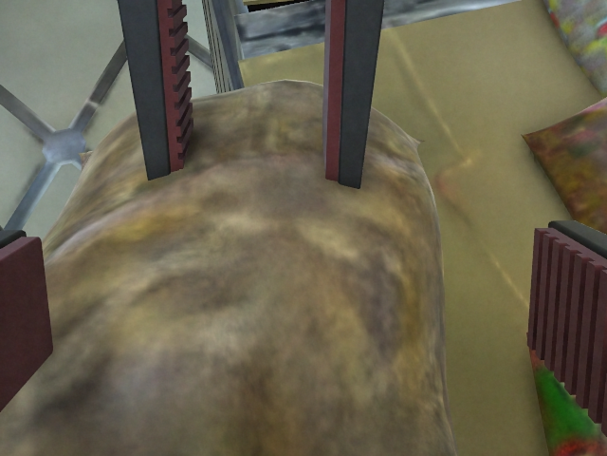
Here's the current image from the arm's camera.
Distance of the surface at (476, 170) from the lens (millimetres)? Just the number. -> 446
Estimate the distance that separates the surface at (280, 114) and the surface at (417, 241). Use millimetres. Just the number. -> 53
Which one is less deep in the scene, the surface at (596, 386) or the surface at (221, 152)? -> surface at (596, 386)
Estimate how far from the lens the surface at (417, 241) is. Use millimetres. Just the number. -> 160
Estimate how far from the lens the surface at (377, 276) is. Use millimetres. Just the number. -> 146
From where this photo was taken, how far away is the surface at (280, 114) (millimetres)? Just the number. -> 180
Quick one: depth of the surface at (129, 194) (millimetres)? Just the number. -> 155
